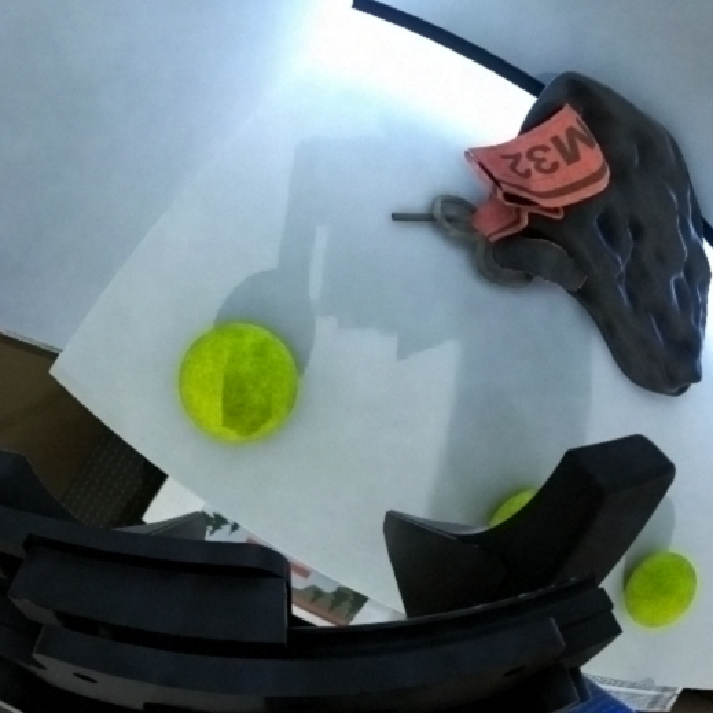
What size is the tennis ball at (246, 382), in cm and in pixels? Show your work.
Actual span ≈ 6.2 cm
Edge pixels: (178, 382), (298, 382)
Apparent span = 298 - 178 = 120 px
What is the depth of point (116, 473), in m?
0.939
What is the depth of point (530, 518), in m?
0.055
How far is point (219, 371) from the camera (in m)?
0.184
